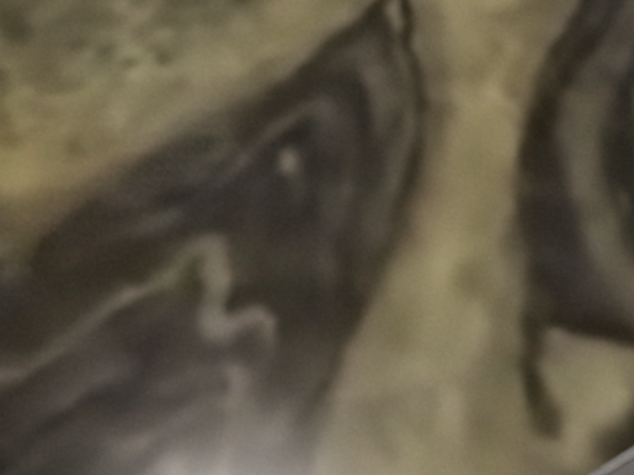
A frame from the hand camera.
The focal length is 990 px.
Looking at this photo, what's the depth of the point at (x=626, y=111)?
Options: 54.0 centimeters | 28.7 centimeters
28.7 centimeters
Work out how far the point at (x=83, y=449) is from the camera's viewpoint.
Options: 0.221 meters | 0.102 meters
0.221 meters
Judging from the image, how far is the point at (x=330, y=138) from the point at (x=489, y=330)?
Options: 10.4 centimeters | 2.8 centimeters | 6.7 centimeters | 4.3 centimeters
6.7 centimeters
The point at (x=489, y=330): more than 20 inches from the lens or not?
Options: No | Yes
No
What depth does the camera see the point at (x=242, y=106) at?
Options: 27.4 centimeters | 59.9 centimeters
27.4 centimeters
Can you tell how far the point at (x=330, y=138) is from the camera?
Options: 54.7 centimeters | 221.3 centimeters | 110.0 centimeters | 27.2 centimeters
27.2 centimeters
